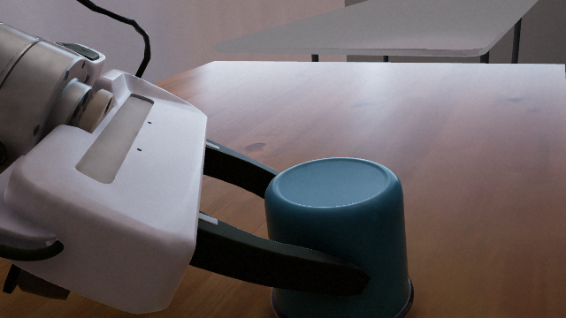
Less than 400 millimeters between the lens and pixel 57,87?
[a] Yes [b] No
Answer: a
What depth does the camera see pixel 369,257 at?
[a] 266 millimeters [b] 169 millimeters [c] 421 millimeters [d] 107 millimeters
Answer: a
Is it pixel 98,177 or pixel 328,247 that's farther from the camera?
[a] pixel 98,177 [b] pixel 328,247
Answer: b
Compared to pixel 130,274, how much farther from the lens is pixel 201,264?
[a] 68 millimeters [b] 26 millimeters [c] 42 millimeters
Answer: c
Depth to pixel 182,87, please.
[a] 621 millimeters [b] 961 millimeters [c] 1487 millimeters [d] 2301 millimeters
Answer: b
